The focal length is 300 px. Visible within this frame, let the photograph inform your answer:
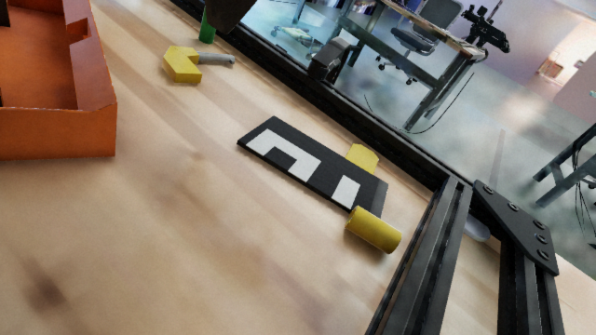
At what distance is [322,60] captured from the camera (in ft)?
0.86

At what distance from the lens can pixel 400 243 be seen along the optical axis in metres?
0.18

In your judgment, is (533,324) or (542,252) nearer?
(533,324)

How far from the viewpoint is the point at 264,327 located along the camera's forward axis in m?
0.11

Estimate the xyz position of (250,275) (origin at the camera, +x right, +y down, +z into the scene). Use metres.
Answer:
(-0.020, 0.045, 0.125)

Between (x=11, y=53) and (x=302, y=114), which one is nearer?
(x=11, y=53)

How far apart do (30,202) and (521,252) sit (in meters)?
0.26

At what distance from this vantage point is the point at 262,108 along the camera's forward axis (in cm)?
23.6

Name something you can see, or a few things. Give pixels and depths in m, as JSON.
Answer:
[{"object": "black rectangular board", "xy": [310, 158], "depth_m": 0.201}, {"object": "yellow bent block", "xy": [174, 67], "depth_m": 0.212}]

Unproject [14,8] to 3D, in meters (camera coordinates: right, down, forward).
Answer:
(-0.186, -0.104, 0.197)

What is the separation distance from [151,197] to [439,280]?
13.6 cm

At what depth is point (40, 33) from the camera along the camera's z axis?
18.8 cm

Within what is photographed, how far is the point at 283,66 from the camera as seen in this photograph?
28.1cm

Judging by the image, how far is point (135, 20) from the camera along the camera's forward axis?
0.27m

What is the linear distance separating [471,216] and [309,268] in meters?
0.16

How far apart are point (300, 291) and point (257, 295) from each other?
1.9 cm

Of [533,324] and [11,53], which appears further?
[11,53]

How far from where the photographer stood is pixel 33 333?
3.35 inches
